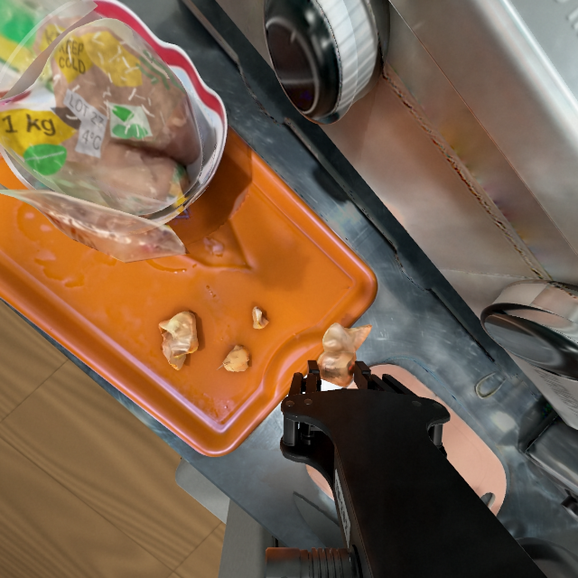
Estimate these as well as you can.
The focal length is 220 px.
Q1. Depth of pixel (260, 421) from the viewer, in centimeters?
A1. about 29.9 cm

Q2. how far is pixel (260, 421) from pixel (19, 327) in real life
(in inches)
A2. about 55.9 in

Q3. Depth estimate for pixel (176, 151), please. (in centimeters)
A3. about 21.6 cm

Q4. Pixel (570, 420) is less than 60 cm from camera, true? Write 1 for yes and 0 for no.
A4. 1

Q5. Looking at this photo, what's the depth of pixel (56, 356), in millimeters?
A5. about 1058 mm

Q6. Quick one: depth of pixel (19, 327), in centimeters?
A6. about 103.4 cm

